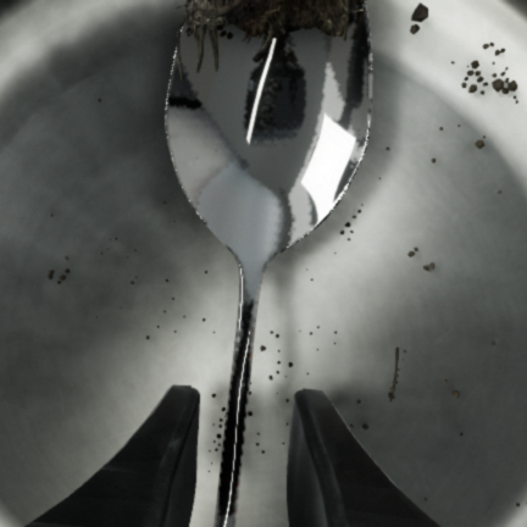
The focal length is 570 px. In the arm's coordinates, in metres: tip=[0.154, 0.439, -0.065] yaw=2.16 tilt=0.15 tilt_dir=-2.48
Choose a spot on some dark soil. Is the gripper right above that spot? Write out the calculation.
Dark soil: pixel (261, 14)
Where the gripper would land: (246, 405)
Gap right in the picture ~ -0.002 m
Gap up in the picture ~ 0.082 m
Picture right, in the arm's axes = (cos(yaw), sin(yaw)) = (cos(2.16), sin(2.16)) = (-0.556, 0.831)
Picture up, in the arm's axes = (-sin(yaw), cos(yaw)) = (-0.831, -0.556)
Move = gap right * picture right + gap up * picture up = -0.002 * (-0.556, 0.831) + 0.082 * (-0.831, -0.556) = (-0.067, -0.047) m
Target = tip + move = (0.154, 0.439) + (-0.067, -0.047) = (0.087, 0.392) m
Distance to move = sqrt((-0.067)**2 + (-0.047)**2) = 0.082 m
Lined up (within 0.02 m)? 0.082 >= 0.02, so no
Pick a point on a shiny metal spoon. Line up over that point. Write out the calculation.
Shiny metal spoon: pixel (308, 125)
Where the gripper would land: (246, 405)
Gap right in the picture ~ 0.009 m
Gap up in the picture ~ 0.064 m
Picture right, in the arm's axes = (cos(yaw), sin(yaw)) = (cos(2.16), sin(2.16)) = (-0.556, 0.831)
Picture up, in the arm's axes = (-sin(yaw), cos(yaw)) = (-0.831, -0.556)
Move = gap right * picture right + gap up * picture up = 0.009 * (-0.556, 0.831) + 0.064 * (-0.831, -0.556) = (-0.058, -0.028) m
Target = tip + move = (0.154, 0.439) + (-0.058, -0.028) = (0.096, 0.411) m
Distance to move = sqrt((-0.058)**2 + (-0.028)**2) = 0.064 m
Lined up before moving (within 0.02 m)? 0.064 >= 0.02, so no
